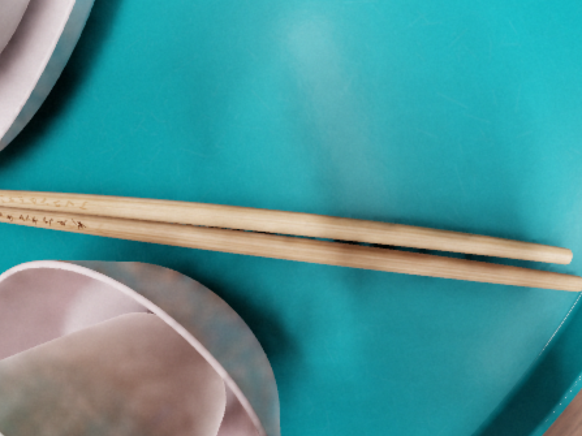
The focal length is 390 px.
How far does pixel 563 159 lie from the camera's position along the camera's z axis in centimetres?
10.3

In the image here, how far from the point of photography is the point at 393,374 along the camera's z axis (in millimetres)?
123

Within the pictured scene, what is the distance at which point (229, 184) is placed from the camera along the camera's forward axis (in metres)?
0.125

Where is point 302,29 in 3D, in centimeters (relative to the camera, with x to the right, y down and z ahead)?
(0.4, -5.9, 11.4)

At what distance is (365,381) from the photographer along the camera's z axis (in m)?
0.125

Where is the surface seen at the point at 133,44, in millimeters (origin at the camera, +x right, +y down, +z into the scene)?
(-56, -64, 125)

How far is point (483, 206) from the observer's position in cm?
11.1

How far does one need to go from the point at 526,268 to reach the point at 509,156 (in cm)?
3.5

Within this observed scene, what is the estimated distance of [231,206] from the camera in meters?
0.121

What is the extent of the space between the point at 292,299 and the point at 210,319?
3.6 centimetres

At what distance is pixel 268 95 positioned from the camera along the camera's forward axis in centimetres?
11.9

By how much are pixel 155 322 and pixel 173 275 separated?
0.019m

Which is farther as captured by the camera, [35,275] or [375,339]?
[375,339]

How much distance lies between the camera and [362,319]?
0.403 ft

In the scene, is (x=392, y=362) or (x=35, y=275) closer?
(x=35, y=275)

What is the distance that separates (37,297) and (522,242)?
0.533 feet

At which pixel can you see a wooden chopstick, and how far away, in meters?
(17, 199), 0.136 meters
